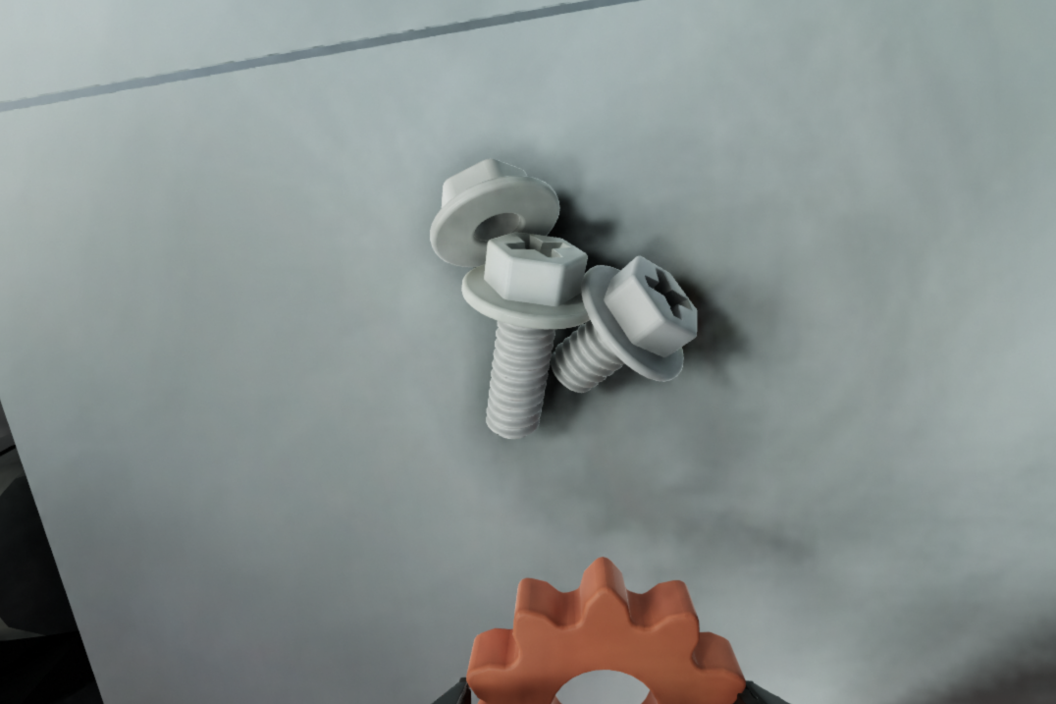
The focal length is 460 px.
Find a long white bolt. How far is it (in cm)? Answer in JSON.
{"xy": [532, 304], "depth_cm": 10.4}
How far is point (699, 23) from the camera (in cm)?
12.1
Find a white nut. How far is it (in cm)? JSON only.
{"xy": [500, 189], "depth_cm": 10.0}
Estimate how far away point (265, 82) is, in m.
0.12
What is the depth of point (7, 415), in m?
0.14
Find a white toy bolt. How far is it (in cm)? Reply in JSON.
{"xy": [651, 336], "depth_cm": 10.5}
